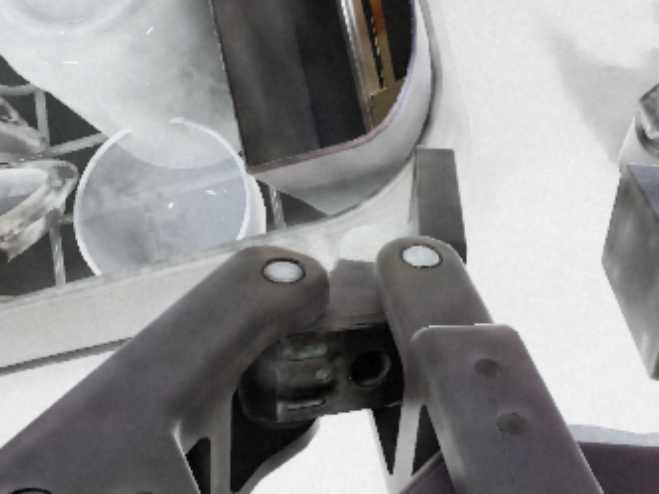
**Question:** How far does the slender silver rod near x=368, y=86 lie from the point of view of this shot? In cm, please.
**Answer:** 30.1 cm

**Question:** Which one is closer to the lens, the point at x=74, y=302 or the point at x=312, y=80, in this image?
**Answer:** the point at x=74, y=302

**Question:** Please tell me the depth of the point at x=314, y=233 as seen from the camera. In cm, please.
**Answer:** 27.2 cm

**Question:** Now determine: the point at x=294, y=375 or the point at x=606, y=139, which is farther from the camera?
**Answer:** the point at x=606, y=139

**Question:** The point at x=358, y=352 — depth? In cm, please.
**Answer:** 12.0 cm

